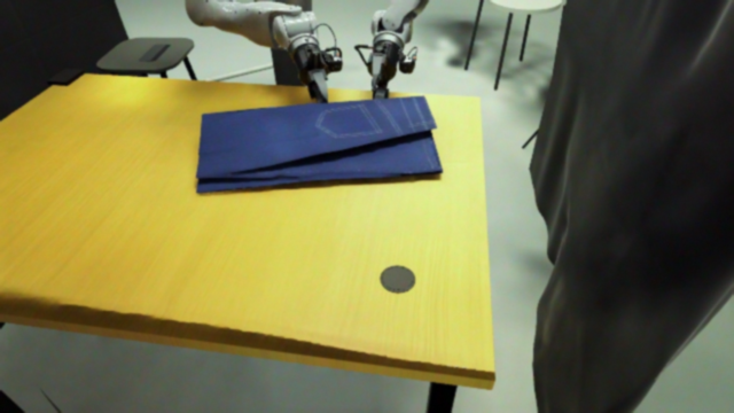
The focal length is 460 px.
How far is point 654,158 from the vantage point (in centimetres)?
98.5

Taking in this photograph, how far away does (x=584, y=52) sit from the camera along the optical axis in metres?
1.524

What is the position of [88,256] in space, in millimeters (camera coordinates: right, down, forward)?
(-489, 88, 813)

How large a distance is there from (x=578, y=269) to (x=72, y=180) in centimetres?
131.0

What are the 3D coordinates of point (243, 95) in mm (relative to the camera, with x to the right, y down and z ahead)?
(-334, -300, 1255)

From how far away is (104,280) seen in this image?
771 millimetres

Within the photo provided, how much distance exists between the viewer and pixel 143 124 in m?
1.149

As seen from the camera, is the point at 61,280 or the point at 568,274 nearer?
the point at 61,280

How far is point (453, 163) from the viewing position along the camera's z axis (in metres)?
1.005

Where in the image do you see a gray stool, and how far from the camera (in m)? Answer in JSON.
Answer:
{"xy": [168, 49], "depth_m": 1.742}

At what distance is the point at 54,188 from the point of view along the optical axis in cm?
96.0

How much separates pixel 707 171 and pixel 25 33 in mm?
1979

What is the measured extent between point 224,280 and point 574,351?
0.959m

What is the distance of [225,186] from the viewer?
3.079 feet

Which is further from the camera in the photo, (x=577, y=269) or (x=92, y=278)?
(x=577, y=269)

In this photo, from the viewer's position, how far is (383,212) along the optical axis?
2.912 feet

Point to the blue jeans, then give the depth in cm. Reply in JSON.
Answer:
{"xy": [400, 131], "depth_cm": 100.6}

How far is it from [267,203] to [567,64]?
134.3 cm

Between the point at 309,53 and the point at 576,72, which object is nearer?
the point at 309,53
